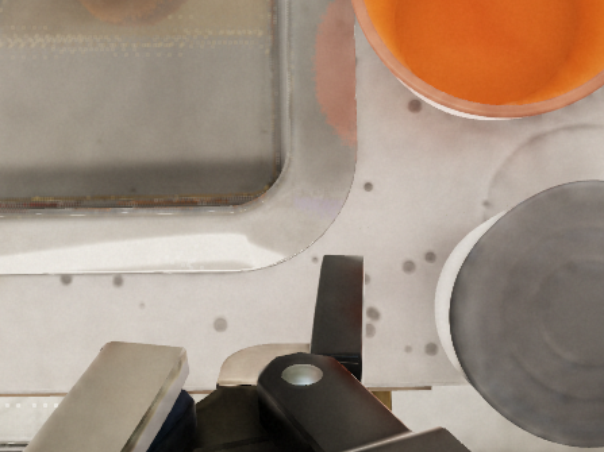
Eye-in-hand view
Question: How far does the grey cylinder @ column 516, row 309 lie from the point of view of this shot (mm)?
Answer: Around 161 millimeters.

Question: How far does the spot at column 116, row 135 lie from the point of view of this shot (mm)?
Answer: Around 299 millimeters.

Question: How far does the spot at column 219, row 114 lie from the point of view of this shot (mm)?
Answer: Around 297 millimeters.

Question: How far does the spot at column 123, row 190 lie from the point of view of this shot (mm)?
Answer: Around 298 millimeters.

